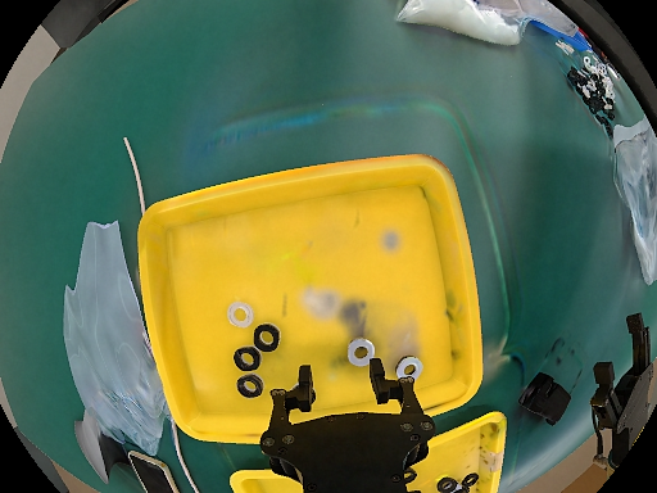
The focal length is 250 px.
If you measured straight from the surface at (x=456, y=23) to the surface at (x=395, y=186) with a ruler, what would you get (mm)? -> 343mm
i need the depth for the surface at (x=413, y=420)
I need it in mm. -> 104mm
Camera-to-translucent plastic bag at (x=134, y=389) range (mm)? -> 187mm
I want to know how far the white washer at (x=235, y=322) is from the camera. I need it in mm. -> 227mm
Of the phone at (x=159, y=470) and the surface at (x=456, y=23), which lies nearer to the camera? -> The phone at (x=159, y=470)
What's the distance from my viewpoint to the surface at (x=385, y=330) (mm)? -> 232mm
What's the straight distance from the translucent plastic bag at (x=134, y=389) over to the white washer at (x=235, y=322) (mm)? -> 155mm
